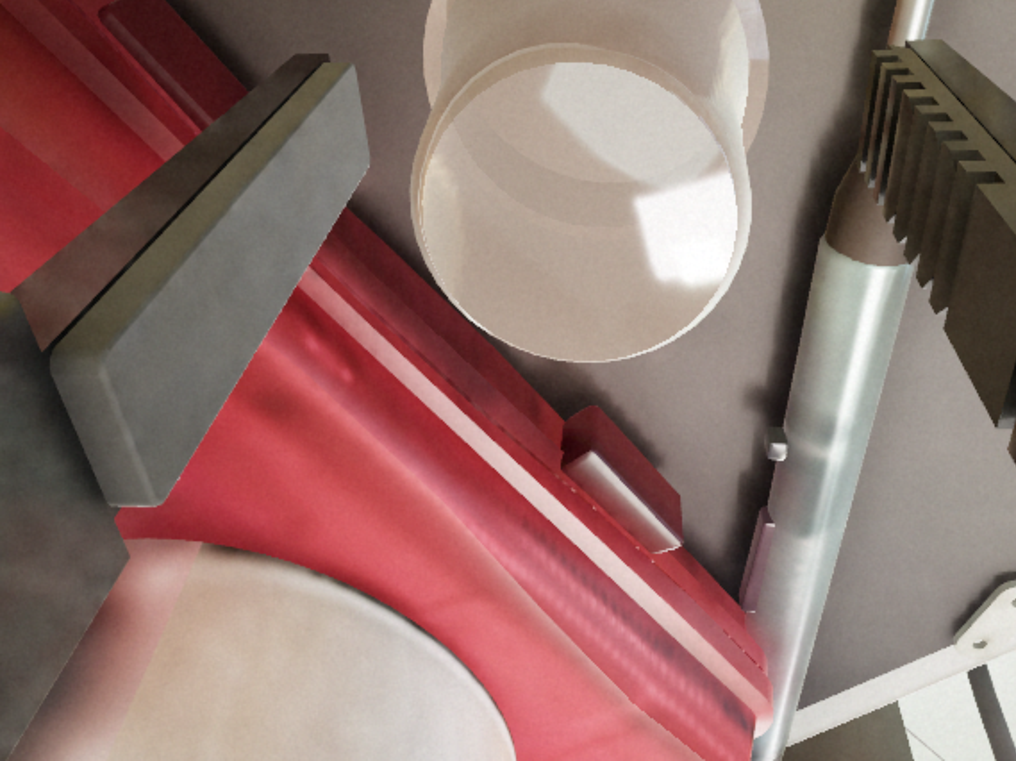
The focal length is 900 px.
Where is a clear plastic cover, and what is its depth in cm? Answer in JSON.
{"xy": [634, 231], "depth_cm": 7.8}
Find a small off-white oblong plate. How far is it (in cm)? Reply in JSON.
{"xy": [995, 618], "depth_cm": 19.5}
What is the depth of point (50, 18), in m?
0.11
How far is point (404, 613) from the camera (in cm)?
14.6
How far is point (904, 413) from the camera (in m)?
0.17
